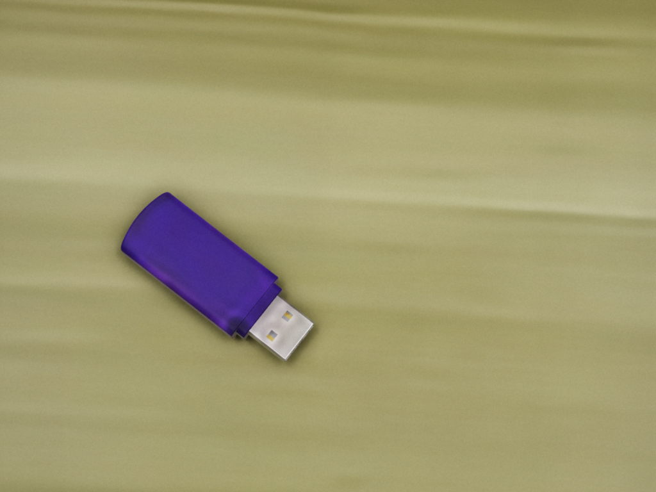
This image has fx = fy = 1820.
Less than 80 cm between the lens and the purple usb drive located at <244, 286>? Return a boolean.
True
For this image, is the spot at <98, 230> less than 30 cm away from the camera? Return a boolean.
False
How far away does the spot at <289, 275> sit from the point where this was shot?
About 45.2 cm
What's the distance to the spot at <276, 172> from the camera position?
About 45.6 cm
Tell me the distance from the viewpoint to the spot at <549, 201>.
About 45.6 cm
